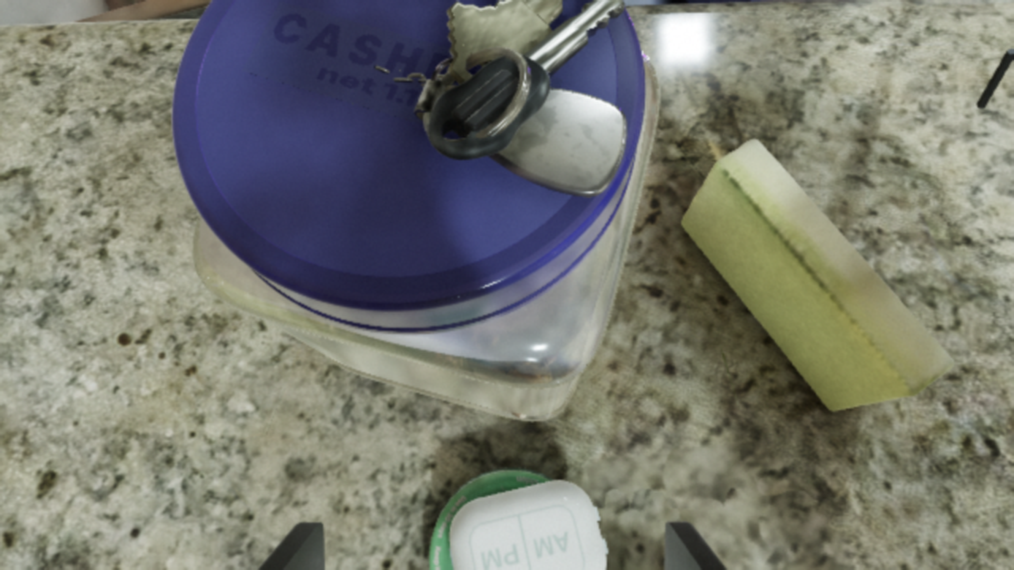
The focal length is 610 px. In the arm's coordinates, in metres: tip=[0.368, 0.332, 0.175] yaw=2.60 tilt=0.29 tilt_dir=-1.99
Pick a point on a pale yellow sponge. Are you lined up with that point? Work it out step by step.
Pale yellow sponge: pixel (759, 243)
Where the gripper would land: (504, 520)
Offset right in the image ~ 0.108 m
Offset up in the image ~ 0.110 m
Image right, in the arm's axes = (cos(yaw), sin(yaw)) = (cos(2.60), sin(2.60)) = (-0.857, 0.516)
Image up, in the arm's axes = (-sin(yaw), cos(yaw)) = (-0.516, -0.857)
Move = offset right * image right + offset up * image up = 0.108 * (-0.857, 0.516) + 0.110 * (-0.516, -0.857) = (-0.149, -0.039) m
New position = tip + move = (0.368, 0.332) + (-0.149, -0.039) = (0.219, 0.293) m
Length of the move = sqrt((-0.149)**2 + (-0.039)**2) = 0.154 m
Lined up (within 0.02 m)? 0.154 >= 0.02, so no
